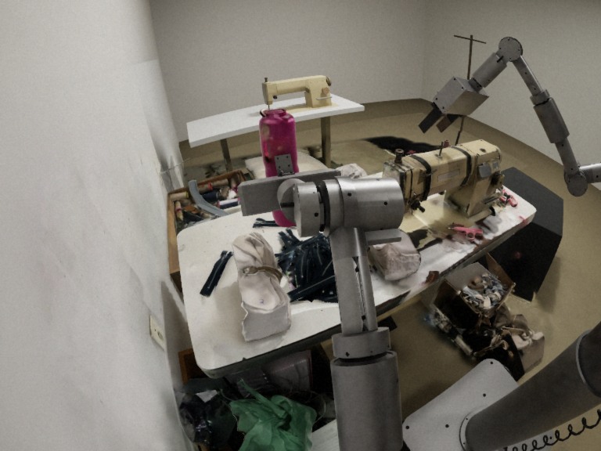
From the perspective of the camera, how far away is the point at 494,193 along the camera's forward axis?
776mm

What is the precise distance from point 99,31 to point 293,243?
1.036m

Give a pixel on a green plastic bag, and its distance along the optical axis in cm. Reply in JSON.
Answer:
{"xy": [291, 431], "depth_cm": 44.8}

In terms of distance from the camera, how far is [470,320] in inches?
45.83

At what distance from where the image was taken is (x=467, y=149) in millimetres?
680

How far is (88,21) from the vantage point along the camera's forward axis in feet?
1.755

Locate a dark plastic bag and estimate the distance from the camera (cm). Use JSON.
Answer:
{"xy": [215, 427], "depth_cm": 53.9}

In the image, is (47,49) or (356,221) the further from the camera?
(47,49)

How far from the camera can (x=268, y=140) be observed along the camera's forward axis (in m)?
0.463

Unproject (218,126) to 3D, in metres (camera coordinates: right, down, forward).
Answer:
(-0.527, -0.638, 1.668)

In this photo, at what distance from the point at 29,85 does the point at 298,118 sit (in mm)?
1551

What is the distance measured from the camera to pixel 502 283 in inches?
50.50

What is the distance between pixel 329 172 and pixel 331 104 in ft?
5.443

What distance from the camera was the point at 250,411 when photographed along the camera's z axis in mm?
476

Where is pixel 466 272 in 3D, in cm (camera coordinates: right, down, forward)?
(88.7, 25.4, 129.8)

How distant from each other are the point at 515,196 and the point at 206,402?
4.014ft

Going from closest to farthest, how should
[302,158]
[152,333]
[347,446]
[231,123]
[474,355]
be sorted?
[347,446] → [152,333] → [474,355] → [302,158] → [231,123]

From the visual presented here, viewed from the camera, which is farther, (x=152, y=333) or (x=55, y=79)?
(x=152, y=333)

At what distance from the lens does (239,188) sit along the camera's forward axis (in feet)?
1.240
